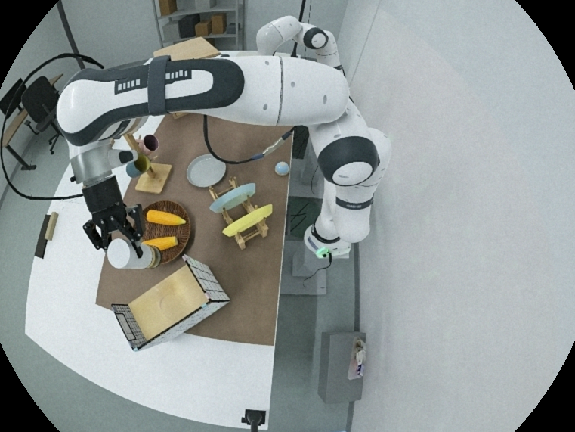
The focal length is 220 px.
Tell me the distance between the camera and the wooden mug rack located at column 147, row 184. (Unit: cm) Number only.
86.0
What is the depth value of the wooden dish rack located at column 264, row 232, in cm? Number only.
79.0
Where along the depth axis is the light blue plate located at column 248, row 189, counting from the camera, in cm? Number only.
69.9
Work out how far the white cylinder bottle located at column 115, row 250 is from the camera's viewpoint. (Unit: cm) Number only.
31.7
Estimate how far from the lens point column 296, row 140 is. (Unit: cm) Number only.
207.4
